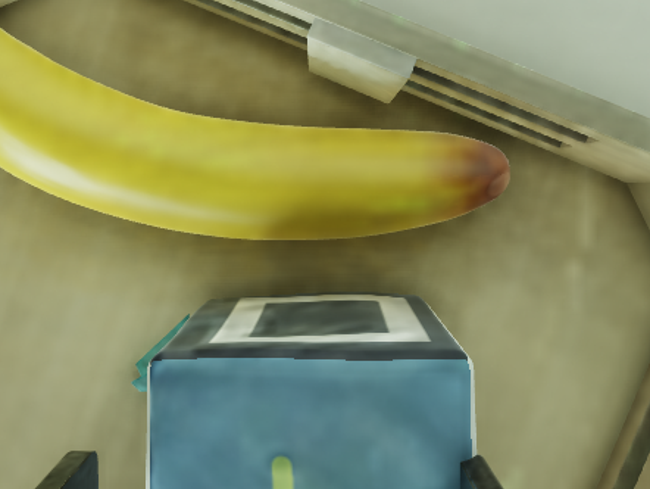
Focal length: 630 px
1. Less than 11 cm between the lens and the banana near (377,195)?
No.
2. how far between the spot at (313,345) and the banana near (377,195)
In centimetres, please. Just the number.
5.1
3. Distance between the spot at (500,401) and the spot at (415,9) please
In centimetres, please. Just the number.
14.3
